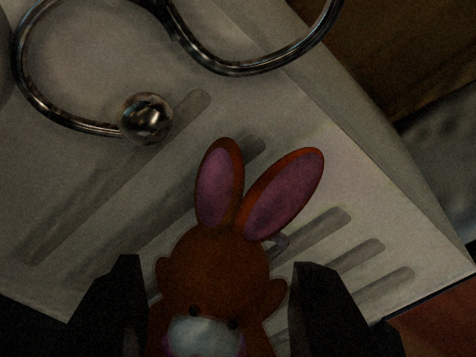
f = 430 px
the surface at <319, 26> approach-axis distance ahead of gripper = 0.6 in
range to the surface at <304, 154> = 3.7 in
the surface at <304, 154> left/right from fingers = right by 0.8 in
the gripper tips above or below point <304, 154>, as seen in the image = below
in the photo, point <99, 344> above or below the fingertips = below
